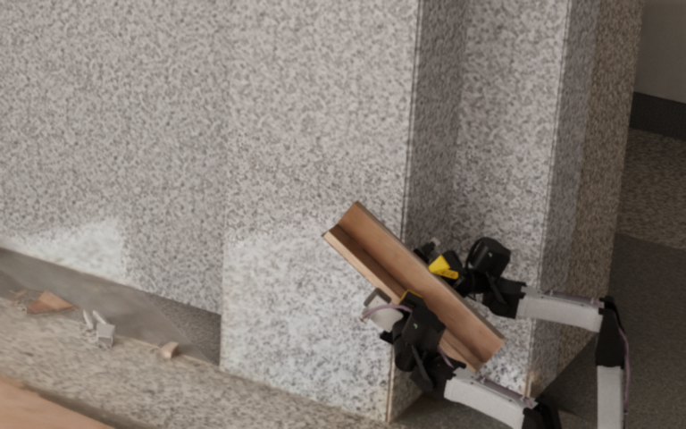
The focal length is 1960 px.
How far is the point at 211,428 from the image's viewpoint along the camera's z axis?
4508 mm

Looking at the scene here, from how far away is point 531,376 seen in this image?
465.4cm

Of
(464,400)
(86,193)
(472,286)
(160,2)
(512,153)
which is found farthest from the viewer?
(86,193)

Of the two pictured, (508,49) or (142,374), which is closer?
(508,49)

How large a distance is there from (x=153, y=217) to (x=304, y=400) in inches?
27.20

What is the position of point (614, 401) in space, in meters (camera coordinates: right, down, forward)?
(0.585, 0.403, 4.209)

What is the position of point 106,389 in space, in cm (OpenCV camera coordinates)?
(-56.1, 41.4, 464.3)

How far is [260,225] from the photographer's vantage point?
4.545 m

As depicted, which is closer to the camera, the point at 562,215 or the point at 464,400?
the point at 464,400

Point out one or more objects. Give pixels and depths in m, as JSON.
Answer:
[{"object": "orange-brown wedge", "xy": [57, 303], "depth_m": 4.984}]

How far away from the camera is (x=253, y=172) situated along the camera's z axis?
4.502m

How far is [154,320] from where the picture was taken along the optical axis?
16.301 ft

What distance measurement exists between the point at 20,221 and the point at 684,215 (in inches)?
76.17

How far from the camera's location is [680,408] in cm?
471.4

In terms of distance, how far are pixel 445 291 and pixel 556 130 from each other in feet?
1.903

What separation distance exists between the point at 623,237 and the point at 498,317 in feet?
3.505

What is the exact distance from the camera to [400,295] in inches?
157.85

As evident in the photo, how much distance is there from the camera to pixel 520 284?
4.176 metres
